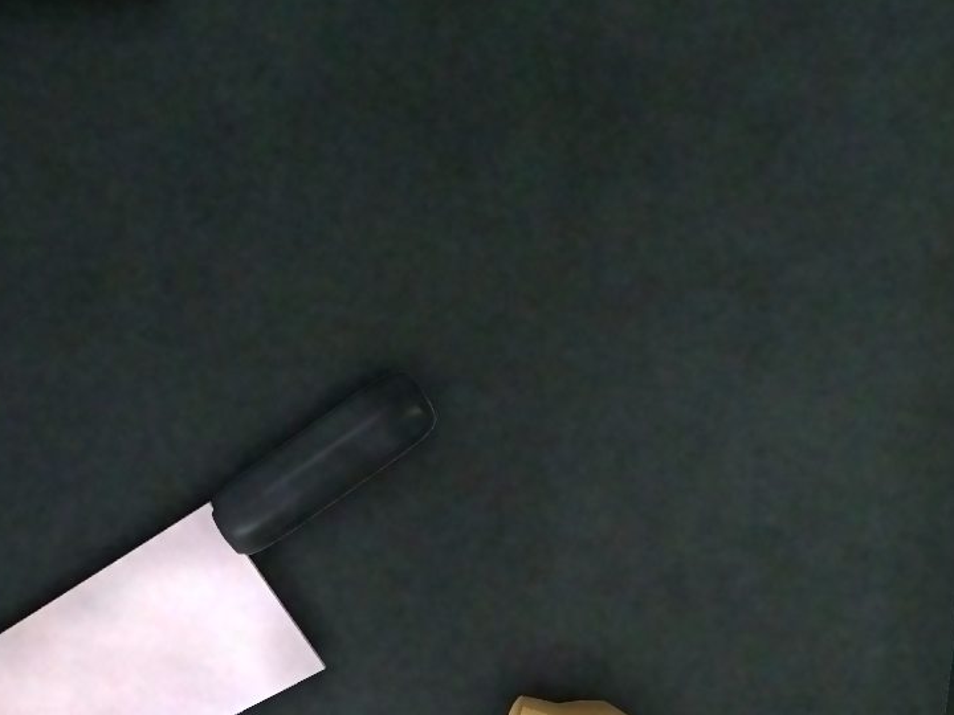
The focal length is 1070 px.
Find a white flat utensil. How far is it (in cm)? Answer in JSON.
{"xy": [51, 702], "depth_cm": 28.1}
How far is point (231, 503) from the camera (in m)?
0.267
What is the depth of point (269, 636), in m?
0.276
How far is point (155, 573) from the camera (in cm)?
27.3
